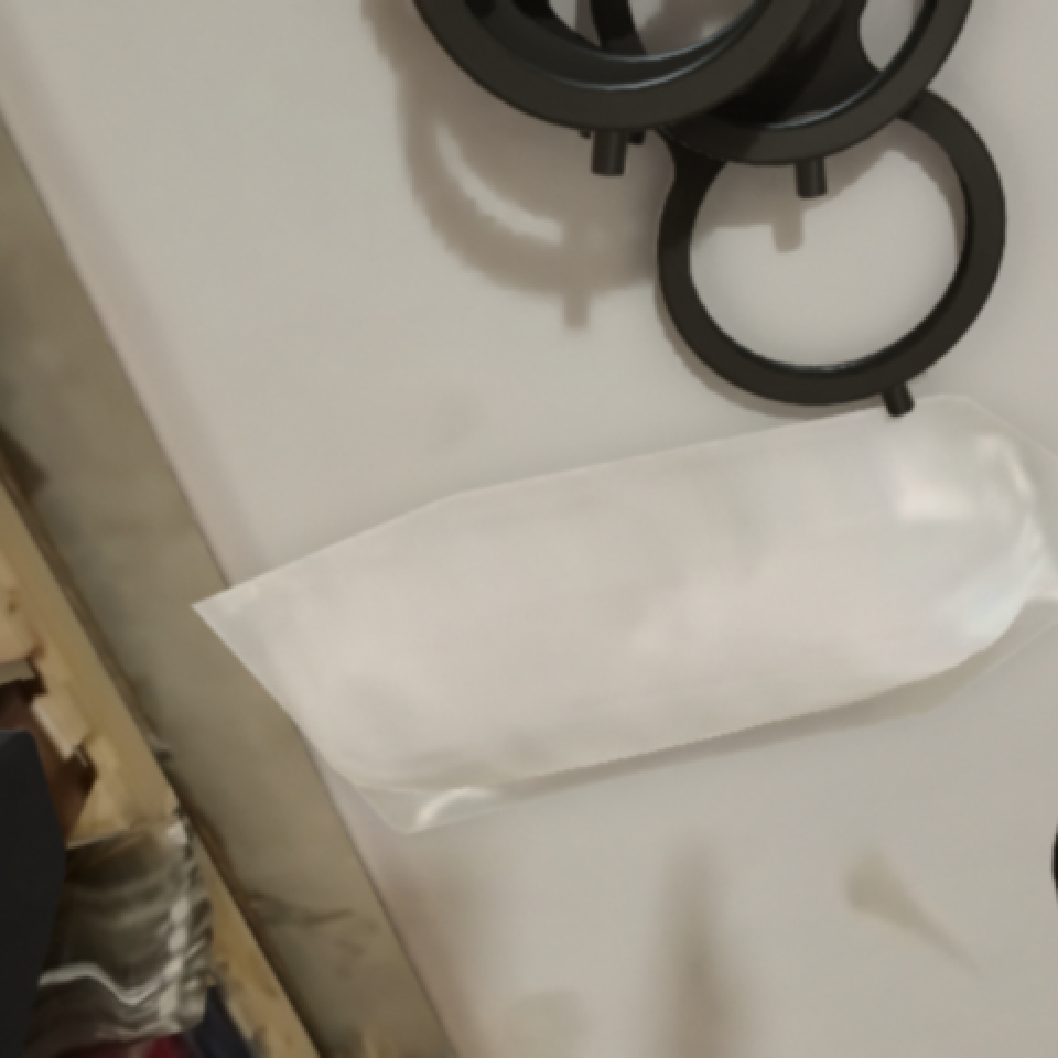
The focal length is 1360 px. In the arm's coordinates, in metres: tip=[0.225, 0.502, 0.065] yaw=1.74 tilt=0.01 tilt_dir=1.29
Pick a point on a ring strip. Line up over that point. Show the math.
Ring strip: pixel (686, 181)
Where the gripper would land: (568, 213)
Error right in the image: about 0.018 m
Error up in the image: about 0.007 m
Image right, in the arm's axes = (cos(yaw), sin(yaw)) = (cos(1.74), sin(1.74)) = (-0.168, 0.986)
Image up, in the arm's axes = (-sin(yaw), cos(yaw)) = (-0.986, -0.168)
Move = error right * image right + error up * image up = 0.018 * (-0.168, 0.986) + 0.007 * (-0.986, -0.168) = (-0.010, 0.017) m
New position = tip + move = (0.225, 0.502) + (-0.010, 0.017) = (0.215, 0.519) m
Distance to move = sqrt((-0.010)^2 + 0.017^2) = 0.01972 m
Lined up before the move (within 0.02 m)? 0.01972 < 0.02, so yes
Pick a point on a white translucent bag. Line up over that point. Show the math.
White translucent bag: pixel (964, 541)
Where the gripper would land: (568, 213)
Error right in the image: about 0.067 m
Error up in the image: about -0.052 m
Image right, in the arm's axes = (cos(yaw), sin(yaw)) = (cos(1.74), sin(1.74)) = (-0.168, 0.986)
Image up, in the arm's axes = (-sin(yaw), cos(yaw)) = (-0.986, -0.168)
Move = error right * image right + error up * image up = 0.067 * (-0.168, 0.986) + (-0.052) * (-0.986, -0.168) = (0.040, 0.075) m
New position = tip + move = (0.225, 0.502) + (0.040, 0.075) = (0.265, 0.577) m
Distance to move = sqrt(0.040^2 + 0.075^2) = 0.085 m
Lined up before the move (within 0.02 m)? 0.085 >= 0.02, so no
